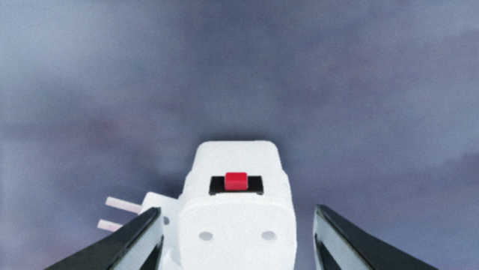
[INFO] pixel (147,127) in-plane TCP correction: 41 millimeters left, 30 millimeters up
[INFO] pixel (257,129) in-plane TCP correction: 7 millimeters right, 29 millimeters up
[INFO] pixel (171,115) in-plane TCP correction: 30 millimeters left, 37 millimeters up
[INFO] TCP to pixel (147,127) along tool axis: 28 millimeters
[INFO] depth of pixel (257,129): 161 millimeters
